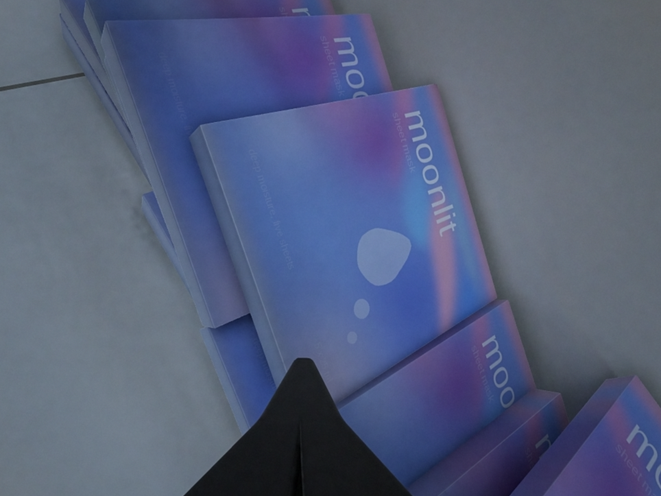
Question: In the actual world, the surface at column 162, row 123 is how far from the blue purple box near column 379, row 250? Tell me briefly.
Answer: The distance is about 12.3 cm.

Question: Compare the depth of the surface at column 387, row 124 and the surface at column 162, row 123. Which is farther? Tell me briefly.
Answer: I think the surface at column 387, row 124.

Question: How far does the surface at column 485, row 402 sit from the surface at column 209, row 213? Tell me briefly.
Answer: About 19.0 cm apart.

